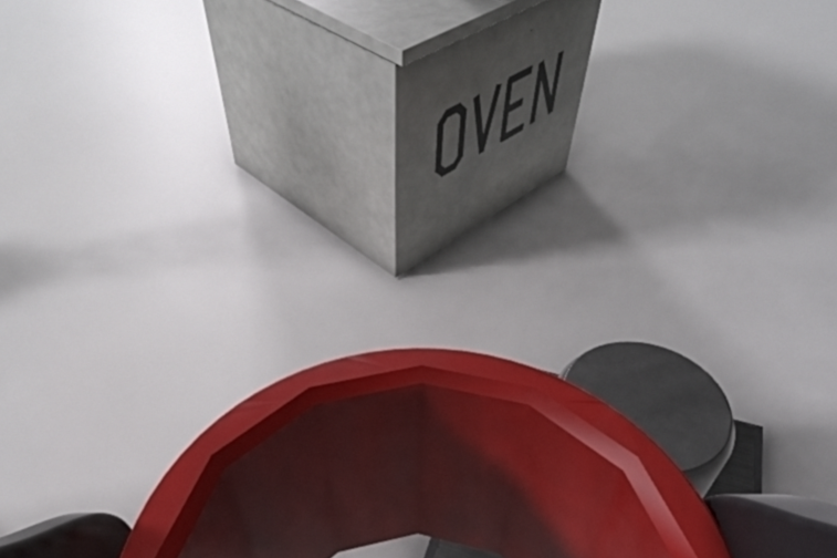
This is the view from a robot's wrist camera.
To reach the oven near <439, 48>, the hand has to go right.
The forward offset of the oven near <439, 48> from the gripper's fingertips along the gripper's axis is 0.173 metres.
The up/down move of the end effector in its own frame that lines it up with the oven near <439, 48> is 0.067 metres up.
